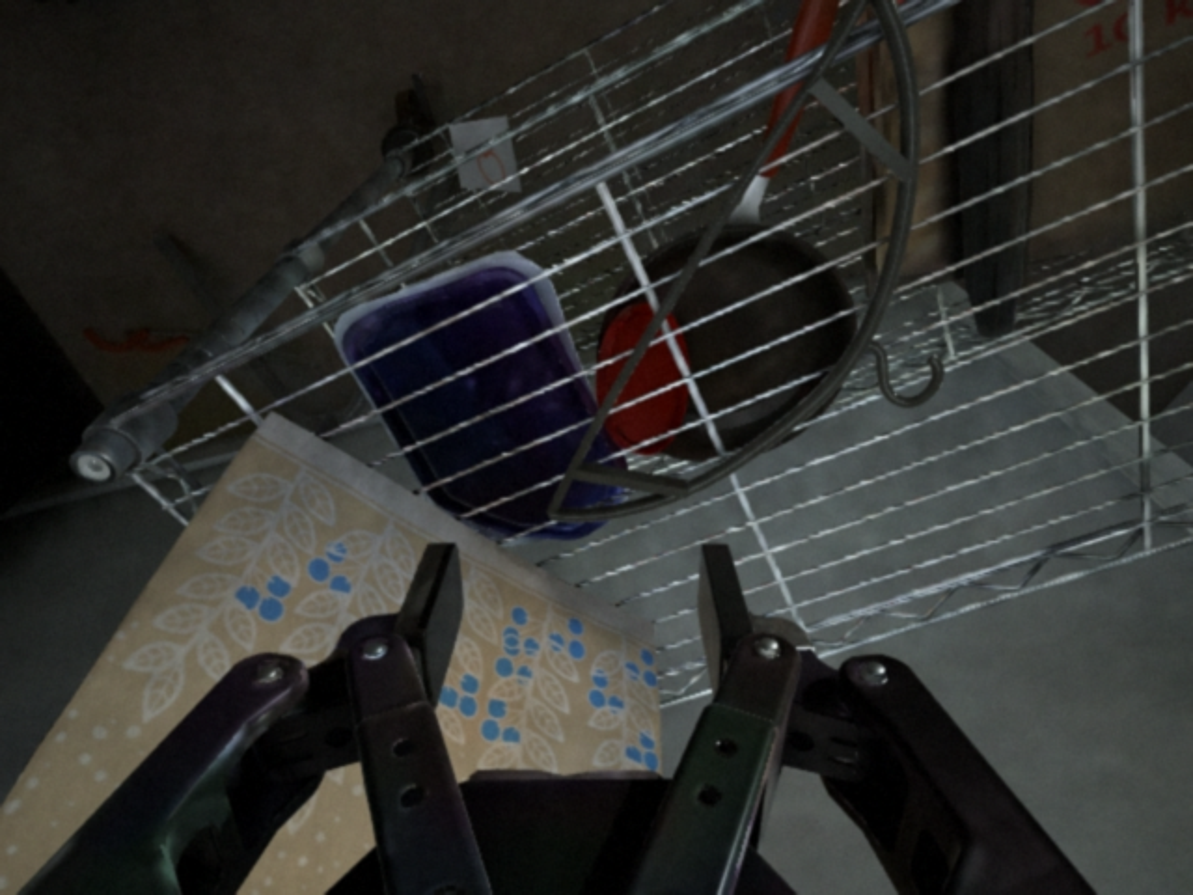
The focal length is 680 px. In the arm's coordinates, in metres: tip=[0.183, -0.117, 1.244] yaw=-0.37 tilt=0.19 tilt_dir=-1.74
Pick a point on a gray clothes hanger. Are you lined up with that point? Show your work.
Gray clothes hanger: at (817, 84)
Going straight down, the gripper lands at: (566, 73)
Gap right in the image: about 0.107 m
Gap up in the image: about 0.091 m
Image right, in the arm's axes = (cos(yaw), sin(yaw)) = (cos(-0.37), sin(-0.37)) = (0.932, -0.362)
Image up, in the arm's axes = (-sin(yaw), cos(yaw)) = (0.362, 0.932)
Move = gap right * image right + gap up * image up = 0.107 * (0.932, -0.362) + 0.091 * (0.362, 0.932) = (0.133, 0.046) m
New position = tip + move = (0.183, -0.117) + (0.133, 0.046) = (0.316, -0.071) m
Length of the move = sqrt(0.133^2 + 0.046^2) = 0.141 m
Lined up (within 0.02 m)? 0.141 >= 0.02, so no
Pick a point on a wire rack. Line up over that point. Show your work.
Wire rack: at (127, 429)
Going straight down, the gripper lands at: (566, 73)
Gap right in the image: about -0.260 m
Gap up in the image: about -0.089 m
Image right, in the arm's axes = (cos(yaw), sin(yaw)) = (cos(-0.37), sin(-0.37)) = (0.932, -0.362)
Image up, in the arm's axes = (-sin(yaw), cos(yaw)) = (0.362, 0.932)
Move = gap right * image right + gap up * image up = -0.260 * (0.932, -0.362) + (-0.089) * (0.362, 0.932) = (-0.275, 0.011) m
New position = tip + move = (0.183, -0.117) + (-0.275, 0.011) = (-0.092, -0.106) m
Length of the move = sqrt((-0.275)^2 + 0.011^2) = 0.275 m
Already lined up (within 0.02 m)? 0.275 >= 0.02, so no
